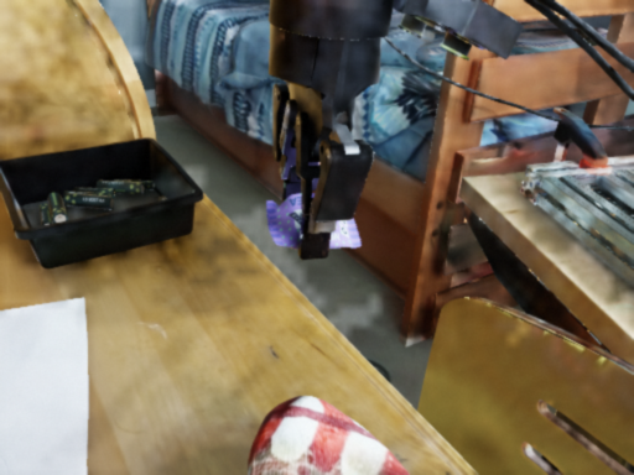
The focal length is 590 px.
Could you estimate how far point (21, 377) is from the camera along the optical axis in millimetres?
418

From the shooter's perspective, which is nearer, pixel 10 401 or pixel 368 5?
pixel 368 5

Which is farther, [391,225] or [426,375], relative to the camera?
[391,225]

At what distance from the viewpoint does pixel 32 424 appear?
383 millimetres

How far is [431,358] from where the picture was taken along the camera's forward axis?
0.512 m

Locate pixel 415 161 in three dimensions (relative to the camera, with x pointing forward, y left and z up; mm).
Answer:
(1516, -251, 195)

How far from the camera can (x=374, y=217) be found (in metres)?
1.790

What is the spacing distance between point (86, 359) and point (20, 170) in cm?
28.6

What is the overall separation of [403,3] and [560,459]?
13.08 inches

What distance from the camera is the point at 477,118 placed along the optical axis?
51.99 inches

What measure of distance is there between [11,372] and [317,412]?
239 mm

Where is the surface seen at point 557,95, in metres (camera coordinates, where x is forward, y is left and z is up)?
(1.435, -0.582, 0.343)

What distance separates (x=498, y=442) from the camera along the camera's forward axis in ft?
1.539

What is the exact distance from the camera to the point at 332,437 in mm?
316

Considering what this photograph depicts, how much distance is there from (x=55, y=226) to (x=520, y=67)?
112.1cm

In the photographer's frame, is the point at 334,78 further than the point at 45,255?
No

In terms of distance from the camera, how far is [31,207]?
63.0cm
